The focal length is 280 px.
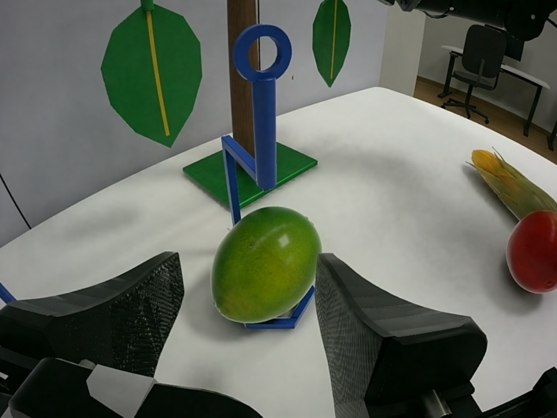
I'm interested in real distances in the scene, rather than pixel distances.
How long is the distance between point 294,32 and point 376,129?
218 millimetres

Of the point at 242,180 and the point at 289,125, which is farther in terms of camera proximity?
the point at 289,125

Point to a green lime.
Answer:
(242, 264)

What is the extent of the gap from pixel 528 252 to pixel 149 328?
268mm

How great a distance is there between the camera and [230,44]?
0.785 feet

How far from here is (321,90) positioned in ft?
1.77

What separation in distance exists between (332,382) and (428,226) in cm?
23.8

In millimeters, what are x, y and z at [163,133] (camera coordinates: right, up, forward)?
(-92, 60, 207)

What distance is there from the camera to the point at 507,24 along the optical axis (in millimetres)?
196

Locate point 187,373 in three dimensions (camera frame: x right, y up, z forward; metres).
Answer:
(-0.060, -0.108, 0.158)

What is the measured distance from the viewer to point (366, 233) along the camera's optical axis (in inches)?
10.16

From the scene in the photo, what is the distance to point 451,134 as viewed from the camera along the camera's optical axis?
0.45 m

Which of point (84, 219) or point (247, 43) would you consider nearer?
point (247, 43)

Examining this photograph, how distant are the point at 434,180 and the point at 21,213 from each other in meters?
0.53

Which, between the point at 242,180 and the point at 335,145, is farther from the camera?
the point at 335,145

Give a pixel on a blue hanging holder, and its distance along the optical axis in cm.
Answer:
(263, 173), 13.2 cm

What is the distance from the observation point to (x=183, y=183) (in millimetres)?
322

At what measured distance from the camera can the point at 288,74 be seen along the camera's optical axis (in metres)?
0.46

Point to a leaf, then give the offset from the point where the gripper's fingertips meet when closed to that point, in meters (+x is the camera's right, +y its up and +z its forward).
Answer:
(153, 59), offset (-0.077, 0.133, 0.060)

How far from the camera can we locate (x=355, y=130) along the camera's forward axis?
0.43 metres
